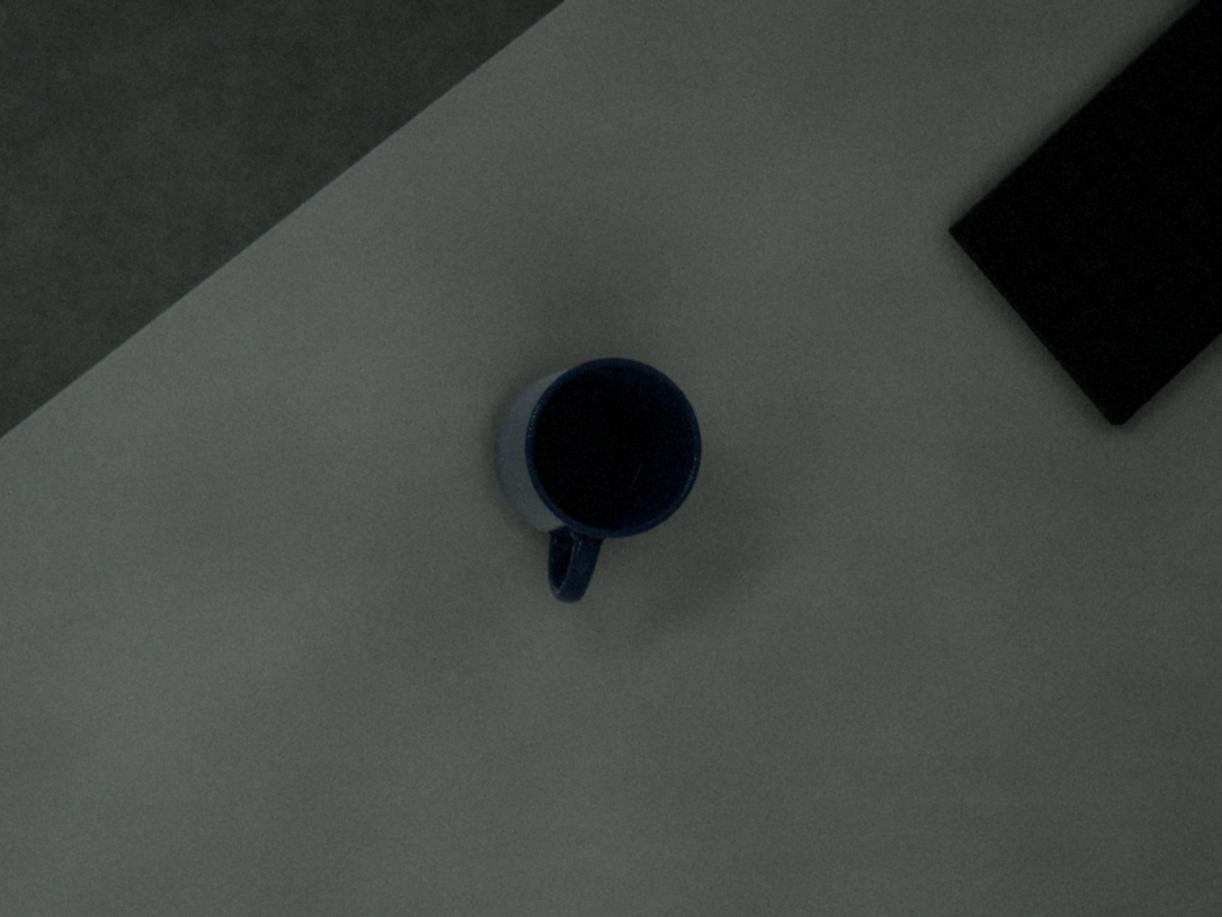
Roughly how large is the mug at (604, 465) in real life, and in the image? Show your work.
Real size ≈ 7.9 cm
Edges: (559, 372), (637, 533)
Size in pixels = √((637 - 559)² + (533 - 372)²) = 179 px
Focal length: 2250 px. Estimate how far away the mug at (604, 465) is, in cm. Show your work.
Distance from the camera = focal length · real size / size in pixels = 2250 · 7.9 / 179 = 99.3 cm
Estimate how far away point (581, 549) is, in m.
1.013
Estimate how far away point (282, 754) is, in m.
1.087
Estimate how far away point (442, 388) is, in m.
1.088
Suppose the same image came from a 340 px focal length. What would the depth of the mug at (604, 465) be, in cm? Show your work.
Distance from the camera = focal length · real size / size in pixels = 340 · 7.9 / 179 = 15.0 cm
